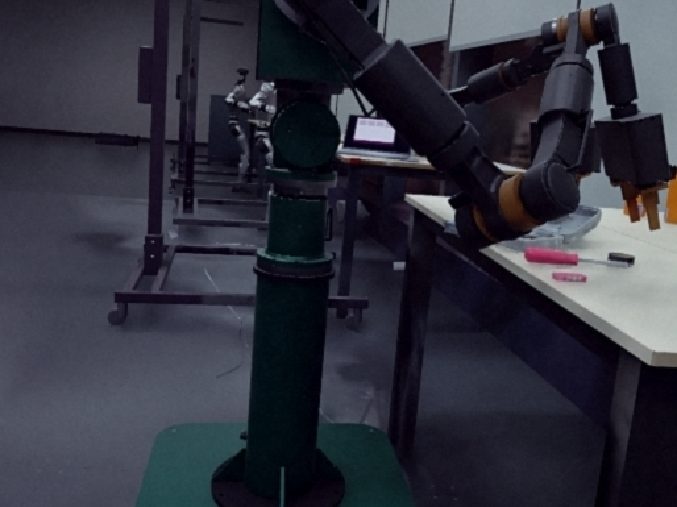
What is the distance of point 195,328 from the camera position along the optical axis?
9.197 ft

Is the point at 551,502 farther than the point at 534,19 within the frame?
No

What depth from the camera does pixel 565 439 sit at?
207.0 cm

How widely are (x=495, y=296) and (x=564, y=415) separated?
83.4 cm

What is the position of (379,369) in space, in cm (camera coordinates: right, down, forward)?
(15.9, 44.0, 251.7)

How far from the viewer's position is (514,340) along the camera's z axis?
280.1cm

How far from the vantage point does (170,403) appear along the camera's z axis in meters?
2.117

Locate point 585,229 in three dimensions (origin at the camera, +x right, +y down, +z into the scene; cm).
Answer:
(45.6, -4.4, 119.6)

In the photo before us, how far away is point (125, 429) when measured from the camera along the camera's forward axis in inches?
76.23

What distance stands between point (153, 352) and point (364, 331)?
0.908 m

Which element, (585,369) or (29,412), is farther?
(585,369)

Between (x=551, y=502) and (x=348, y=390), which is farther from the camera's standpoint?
(x=348, y=390)

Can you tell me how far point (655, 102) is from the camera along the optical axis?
2.010 meters

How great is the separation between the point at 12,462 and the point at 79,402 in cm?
35.7

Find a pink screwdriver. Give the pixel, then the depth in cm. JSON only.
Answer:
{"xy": [560, 257], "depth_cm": 101.9}

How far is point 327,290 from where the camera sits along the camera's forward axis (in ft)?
3.820

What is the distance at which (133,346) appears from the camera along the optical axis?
255.3 centimetres

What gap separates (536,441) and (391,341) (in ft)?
2.960
